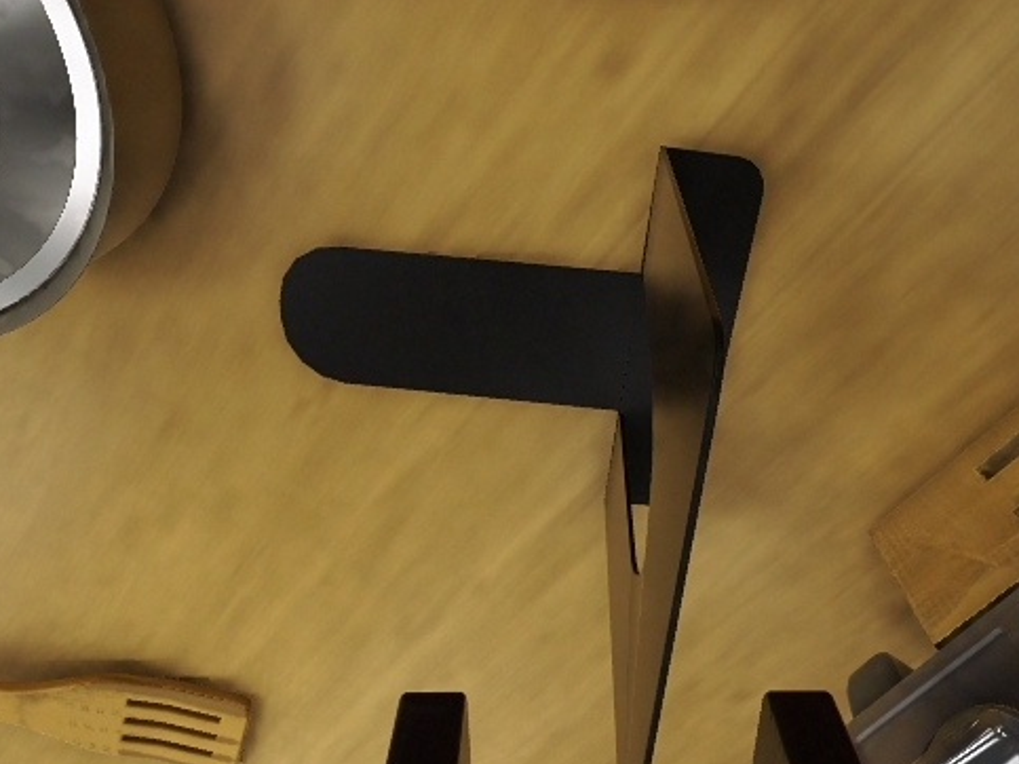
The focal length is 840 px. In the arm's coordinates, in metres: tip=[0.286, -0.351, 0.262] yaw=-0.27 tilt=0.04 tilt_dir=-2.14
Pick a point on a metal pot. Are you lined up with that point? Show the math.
Metal pot: at (106, 17)
Spot straight below the gripper: (578, 277)
Error right in the picture ≈ -0.112 m
Error up in the picture ≈ 0.071 m
Picture right, in the arm's axes = (cos(yaw), sin(yaw)) = (cos(-0.27), sin(-0.27)) = (0.964, -0.267)
Picture up, in the arm's axes = (-sin(yaw), cos(yaw)) = (0.267, 0.964)
Move = error right · picture right + error up · picture up = -0.112 · (0.964, -0.267) + 0.071 · (0.267, 0.964) = (-0.089, 0.098) m
New position = tip + move = (0.286, -0.351) + (-0.089, 0.098) = (0.197, -0.253) m
Length of the move = √((-0.089)² + 0.098²) = 0.132 m
Lined up (within 0.02 m)? 0.132 ≥ 0.02, so no
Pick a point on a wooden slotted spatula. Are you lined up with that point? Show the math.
Wooden slotted spatula: at (133, 722)
Spot straight below the gripper: (578, 277)
Error right in the picture ≈ -0.184 m
Error up in the picture ≈ -0.189 m
Picture right, in the arm's axes = (cos(yaw), sin(yaw)) = (cos(-0.27), sin(-0.27)) = (0.964, -0.267)
Picture up, in the arm's axes = (-sin(yaw), cos(yaw)) = (0.267, 0.964)
Move = error right · picture right + error up · picture up = -0.184 · (0.964, -0.267) + (-0.189) · (0.267, 0.964) = (-0.228, -0.133) m
New position = tip + move = (0.286, -0.351) + (-0.228, -0.133) = (0.058, -0.484) m
Length of the move = √((-0.228)² + (-0.133)²) = 0.264 m
Lined up (within 0.02 m)? 0.264 ≥ 0.02, so no
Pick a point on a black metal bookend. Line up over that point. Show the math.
Black metal bookend: at (366, 302)
Spot straight below the gripper: (578, 277)
Error right in the picture ≈ -0.067 m
Error up in the picture ≈ -0.008 m
Picture right, in the arm's axes = (cos(yaw), sin(yaw)) = (cos(-0.27), sin(-0.27)) = (0.964, -0.267)
Picture up, in the arm's axes = (-sin(yaw), cos(yaw)) = (0.267, 0.964)
Move = error right · picture right + error up · picture up = -0.067 · (0.964, -0.267) + (-0.008) · (0.267, 0.964) = (-0.067, 0.010) m
New position = tip + move = (0.286, -0.351) + (-0.067, 0.010) = (0.219, -0.341) m
Length of the move = √((-0.067)² + 0.010²) = 0.068 m
Lined up already (within 0.02 m)? 0.068 ≥ 0.02, so no
